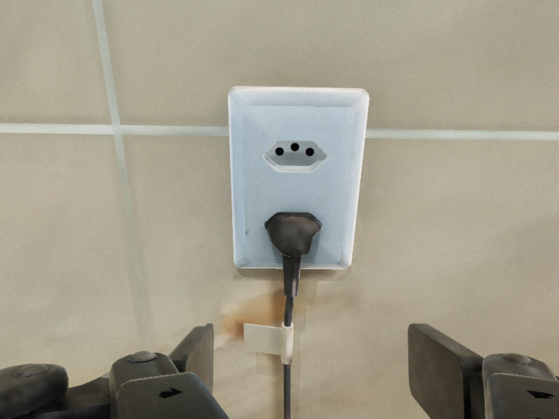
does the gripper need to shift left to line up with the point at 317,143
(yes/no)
no
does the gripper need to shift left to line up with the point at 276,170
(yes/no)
yes
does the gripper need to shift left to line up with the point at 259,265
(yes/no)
yes
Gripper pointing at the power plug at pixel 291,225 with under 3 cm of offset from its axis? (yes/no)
no
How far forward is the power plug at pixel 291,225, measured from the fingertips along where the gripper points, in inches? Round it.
4 in forward.
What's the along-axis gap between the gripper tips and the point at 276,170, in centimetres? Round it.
The point at 276,170: 10 cm.
